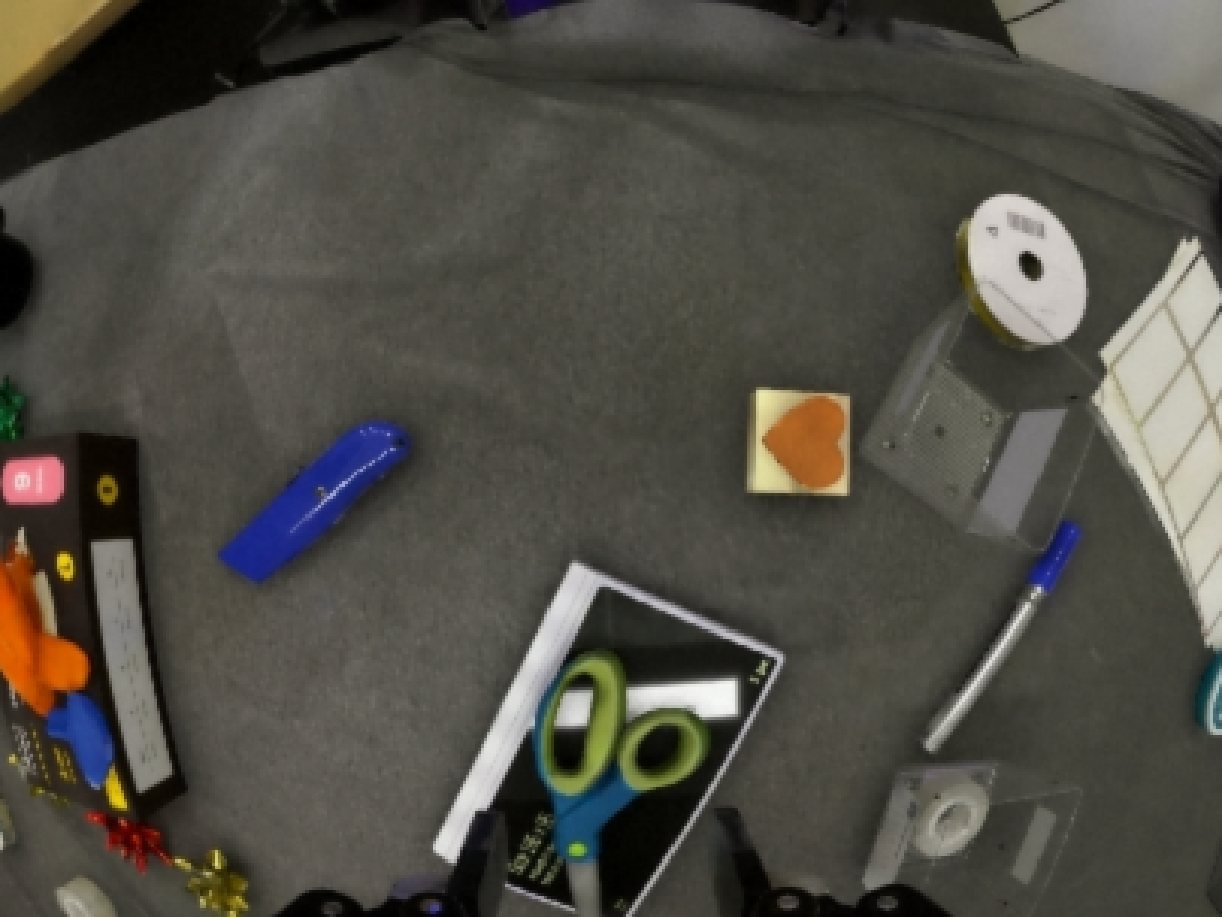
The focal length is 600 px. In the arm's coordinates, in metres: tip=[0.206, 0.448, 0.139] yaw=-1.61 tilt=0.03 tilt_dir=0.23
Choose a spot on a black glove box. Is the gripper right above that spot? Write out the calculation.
Black glove box: at (101, 528)
Where the gripper would land: (605, 683)
Offset right in the picture ≈ -0.297 m
Offset up in the picture ≈ 0.059 m
Picture right, in the arm's axes = (cos(yaw), sin(yaw)) = (cos(-1.61), sin(-1.61)) = (-0.039, -0.999)
Picture up, in the arm's axes = (-sin(yaw), cos(yaw)) = (0.999, -0.039)
Move = offset right * picture right + offset up * picture up = -0.297 * (-0.039, -0.999) + 0.059 * (0.999, -0.039) = (0.071, 0.294) m
Goal = tip + move = (0.206, 0.448) + (0.071, 0.294) = (0.277, 0.742) m
Length of the move = sqrt(0.071^2 + 0.294^2) = 0.302 m
Lined up (within 0.02 m)? 0.302 >= 0.02, so no
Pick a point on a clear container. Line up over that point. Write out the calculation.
Clear container: at (957, 434)
Where the gripper would land: (605, 683)
Offset right in the picture ≈ 0.202 m
Offset up in the picture ≈ 0.117 m
Picture right, in the arm's axes = (cos(yaw), sin(yaw)) = (cos(-1.61), sin(-1.61)) = (-0.039, -0.999)
Picture up, in the arm's axes = (-sin(yaw), cos(yaw)) = (0.999, -0.039)
Move = offset right * picture right + offset up * picture up = 0.202 * (-0.039, -0.999) + 0.117 * (0.999, -0.039) = (0.109, -0.206) m
Goal = tip + move = (0.206, 0.448) + (0.109, -0.206) = (0.315, 0.242) m
Length of the move = sqrt(0.109^2 + (-0.206)^2) = 0.233 m
Lined up before the move (within 0.02 m)? 0.233 >= 0.02, so no
